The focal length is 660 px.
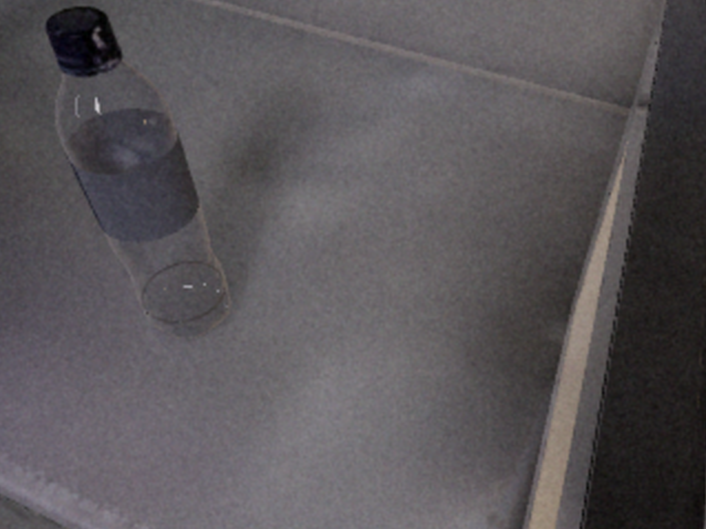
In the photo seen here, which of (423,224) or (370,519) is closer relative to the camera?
(370,519)

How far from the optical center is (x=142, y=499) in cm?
41.5

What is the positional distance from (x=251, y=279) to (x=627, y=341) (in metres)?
0.40

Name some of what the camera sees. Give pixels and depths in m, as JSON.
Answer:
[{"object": "water bottle", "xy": [142, 184], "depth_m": 0.396}]

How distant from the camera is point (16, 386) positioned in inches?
18.95

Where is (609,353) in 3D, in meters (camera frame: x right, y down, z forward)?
(0.067, 0.023, 0.165)

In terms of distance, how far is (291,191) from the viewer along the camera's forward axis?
610mm

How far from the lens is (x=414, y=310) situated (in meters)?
0.51

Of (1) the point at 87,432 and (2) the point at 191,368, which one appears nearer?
(1) the point at 87,432

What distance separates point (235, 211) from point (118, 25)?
0.37 metres

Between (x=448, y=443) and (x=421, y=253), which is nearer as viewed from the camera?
(x=448, y=443)

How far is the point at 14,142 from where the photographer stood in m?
0.68

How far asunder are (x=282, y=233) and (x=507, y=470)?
0.28 meters

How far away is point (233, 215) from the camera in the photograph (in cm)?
59.1

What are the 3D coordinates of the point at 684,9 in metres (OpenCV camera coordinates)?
(0.146, -0.111, 0.284)

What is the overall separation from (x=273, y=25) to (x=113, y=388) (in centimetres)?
50.6

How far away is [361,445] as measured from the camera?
1.405ft

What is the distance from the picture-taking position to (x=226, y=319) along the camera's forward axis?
0.51 m
